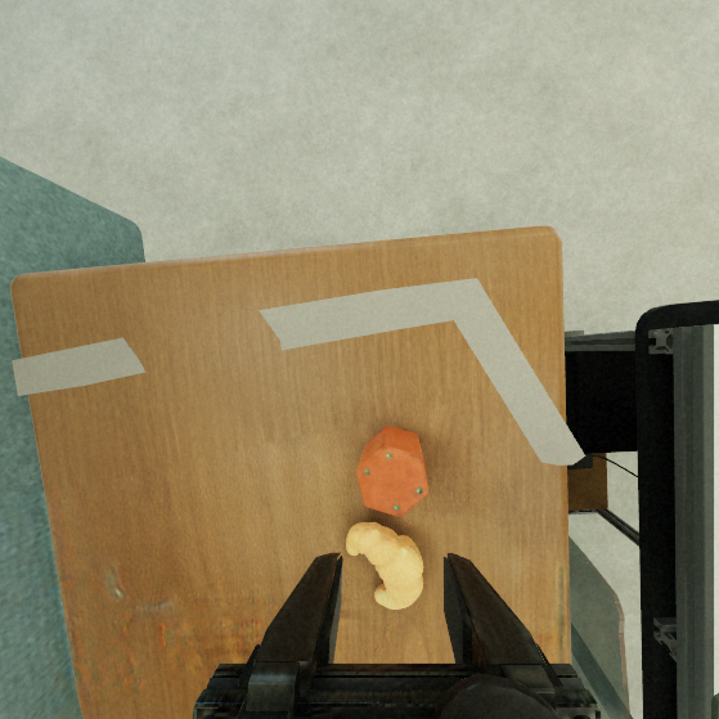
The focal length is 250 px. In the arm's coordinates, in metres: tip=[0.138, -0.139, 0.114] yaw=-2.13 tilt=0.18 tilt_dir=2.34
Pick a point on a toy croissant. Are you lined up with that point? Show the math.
Toy croissant: at (408, 562)
Going straight down, the gripper lands at: (394, 486)
Offset right in the picture: about 0.010 m
Offset up in the picture: about -0.036 m
Picture right, in the arm's axes = (cos(yaw), sin(yaw)) = (cos(-2.13), sin(-2.13)) = (-0.531, -0.848)
Picture up, in the arm's axes = (-sin(yaw), cos(yaw)) = (0.848, -0.531)
Move = offset right * picture right + offset up * picture up = 0.010 * (-0.531, -0.848) + (-0.036) * (0.848, -0.531) = (-0.036, 0.011) m
New position = tip + move = (0.138, -0.139) + (-0.036, 0.011) = (0.102, -0.128) m
Distance to move = sqrt((-0.036)^2 + 0.011^2) = 0.038 m
Lined up (within 0.02 m)? 0.038 >= 0.02, so no
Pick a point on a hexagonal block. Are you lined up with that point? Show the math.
Hexagonal block: at (403, 463)
Going straight down, the gripper lands at: (394, 486)
Offset right in the picture: about 0.006 m
Offset up in the picture: about 0.036 m
Picture right, in the arm's axes = (cos(yaw), sin(yaw)) = (cos(-2.13), sin(-2.13)) = (-0.531, -0.848)
Picture up, in the arm's axes = (-sin(yaw), cos(yaw)) = (0.848, -0.531)
Move = offset right * picture right + offset up * picture up = 0.006 * (-0.531, -0.848) + 0.036 * (0.848, -0.531) = (0.027, -0.024) m
New position = tip + move = (0.138, -0.139) + (0.027, -0.024) = (0.165, -0.163) m
Distance to move = sqrt(0.027^2 + (-0.024)^2) = 0.036 m
Lined up (within 0.02 m)? 0.036 >= 0.02, so no
